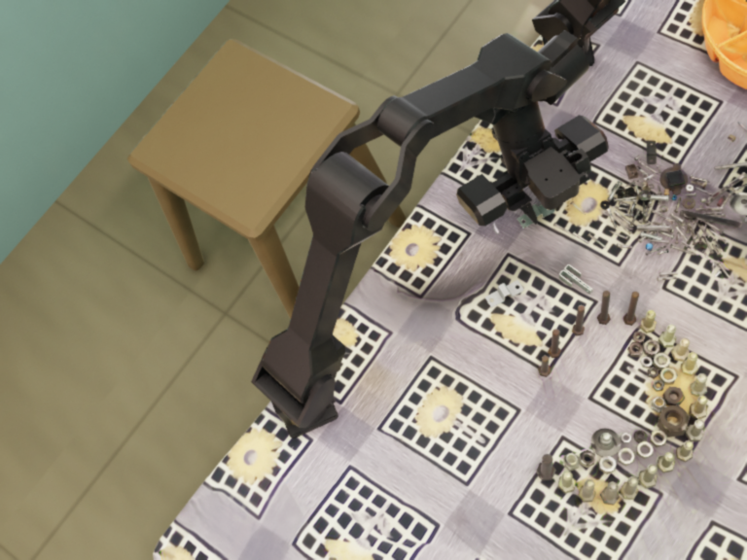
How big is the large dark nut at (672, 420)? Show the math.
Real span ≈ 3.9 cm
Opposite edges: (667, 437), (678, 405)
Span in pixels = √((678 − 667)² + (437 − 405)²) = 34 px
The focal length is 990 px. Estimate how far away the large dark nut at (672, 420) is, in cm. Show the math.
Distance from the camera = focal length × real span / span in pixels = 990 × 3.9 / 34 = 113.6 cm
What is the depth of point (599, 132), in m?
1.189
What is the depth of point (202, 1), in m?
2.227
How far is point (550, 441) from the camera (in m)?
1.181
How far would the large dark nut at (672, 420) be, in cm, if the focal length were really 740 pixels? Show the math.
Distance from the camera = focal length × real span / span in pixels = 740 × 3.9 / 34 = 84.9 cm
